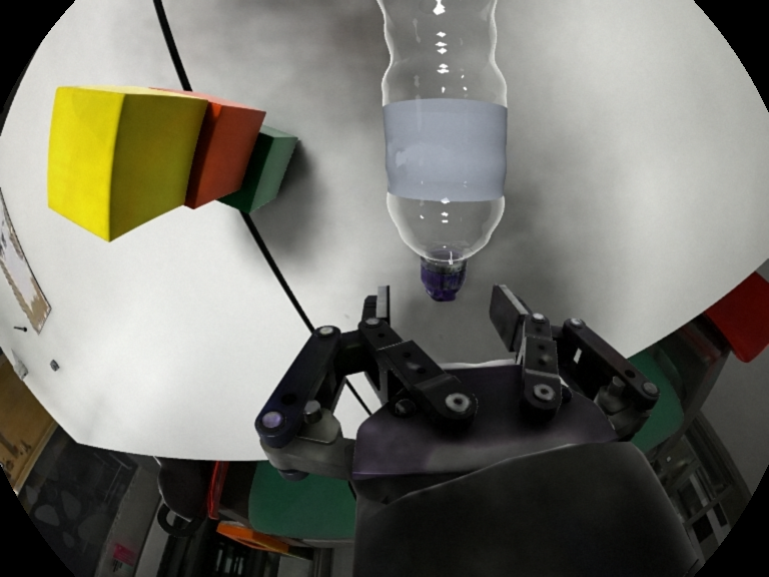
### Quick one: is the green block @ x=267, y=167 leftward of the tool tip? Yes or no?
Yes.

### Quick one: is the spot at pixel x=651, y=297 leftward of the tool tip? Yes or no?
No.

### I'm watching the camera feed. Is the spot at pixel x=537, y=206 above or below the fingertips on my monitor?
Above.

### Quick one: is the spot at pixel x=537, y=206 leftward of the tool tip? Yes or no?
No.

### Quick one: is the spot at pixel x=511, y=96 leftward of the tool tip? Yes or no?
No.

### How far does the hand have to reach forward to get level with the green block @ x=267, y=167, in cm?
2.0 cm.

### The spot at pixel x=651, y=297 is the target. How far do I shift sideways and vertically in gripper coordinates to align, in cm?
Right by 29.0 cm / down by 3.8 cm.

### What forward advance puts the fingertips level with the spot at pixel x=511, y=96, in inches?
2.4 in.

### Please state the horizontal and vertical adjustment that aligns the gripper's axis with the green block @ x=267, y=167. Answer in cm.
Left by 10.4 cm / up by 7.6 cm.

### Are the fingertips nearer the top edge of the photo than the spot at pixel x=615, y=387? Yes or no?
Yes.

